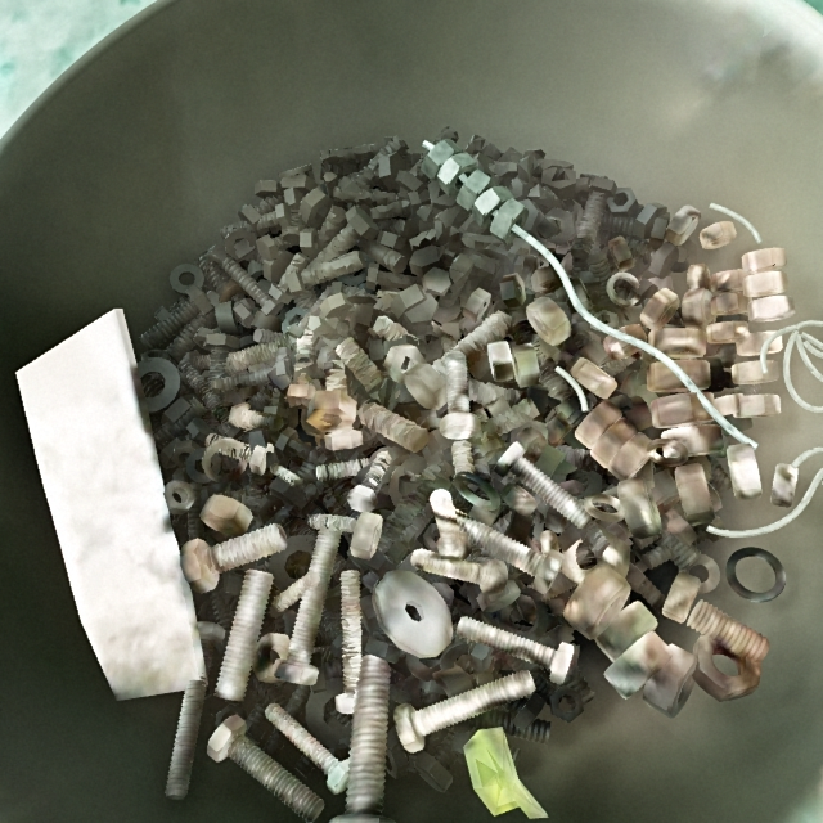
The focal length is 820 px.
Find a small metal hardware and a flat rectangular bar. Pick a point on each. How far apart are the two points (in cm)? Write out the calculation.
Small metal hardware: at (349, 376), depth ≈ 31.5 cm
Flat rectangular bar: at (134, 625), depth ≈ 27.3 cm
Difference in the image plane ≈ 10.9 cm
Depth difference = 31.5 − 27.3 = 4.2 cm
Straight-line distance = √(difference in the image plane² + depth difference²) = √(10.9² + 4.2²) = 11.7 cm
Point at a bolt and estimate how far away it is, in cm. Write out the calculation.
Position in the image: (301, 670)
Edge pixels: (292, 682), (331, 530)
Span in the image = √((331 − 292)² + (682 − 530)²) = 157 px
Actual span ≈ 5.0 cm
Distance from the camera = focal length × actual span / span in the image = 820 × 5.0 / 157 = 26.1 cm
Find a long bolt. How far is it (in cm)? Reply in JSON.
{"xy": [374, 674], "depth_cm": 26.4}
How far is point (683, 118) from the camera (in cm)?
30.5
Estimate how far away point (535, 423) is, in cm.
28.9
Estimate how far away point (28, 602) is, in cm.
27.4
